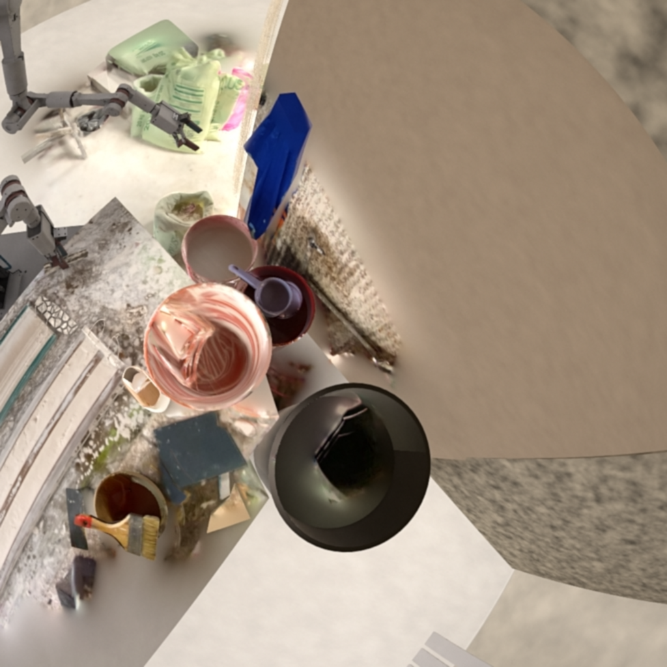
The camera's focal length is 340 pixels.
[request] What's the difference between how far the lilac plastic scoop at 266,292 is and how far the cream molding at 83,370 is from the camera? In cm, please.
[reply] by 57.1 cm
[request] What's the difference between how far the large black container at 355,495 is and how far the dark blue square at 187,440 is from the camera? In cm, please.
[reply] by 37.5 cm
[request] Would you say pixel 162,245 is behind the dark grey rectangular slab at 74,499, depth-wise, from the camera's view? (yes/no)
[reply] Yes.
[request] Is the pink bucket at 201,357 nearer the camera than pixel 529,516, or is it the reverse?
[reply] Should be the pink bucket at 201,357.
[request] Which one is farther, camera-wise: pixel 15,376 or pixel 24,243?
[reply] That would be pixel 24,243.
[request] how far between the large black container at 355,495 and the lilac plastic scoop at 266,292
In cm, please.
[reply] Close to 78.2 cm.
[request] How much farther from the viewer is pixel 196,243 than pixel 228,350? In cm, please.
[reply] It's 48.1 cm farther away.
[request] Camera-to-pixel 512,489 range? In cm, please.
[reply] The depth is 111.6 cm.
